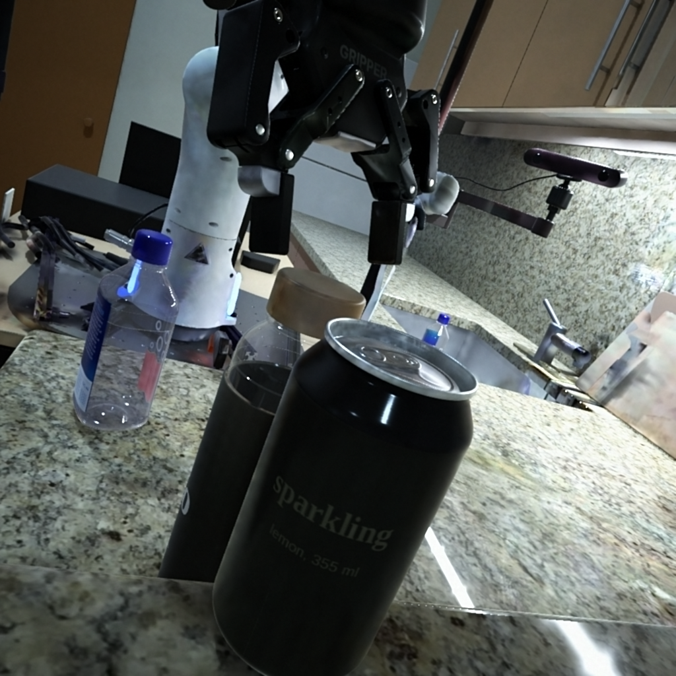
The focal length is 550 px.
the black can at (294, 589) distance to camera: 17.5 centimetres.
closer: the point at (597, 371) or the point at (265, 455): The point at (265, 455).
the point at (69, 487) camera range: 41.3 centimetres.
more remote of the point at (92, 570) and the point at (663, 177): The point at (663, 177).
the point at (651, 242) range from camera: 135.8 centimetres.
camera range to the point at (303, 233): 210.1 centimetres.
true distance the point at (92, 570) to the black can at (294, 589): 23.9 centimetres.
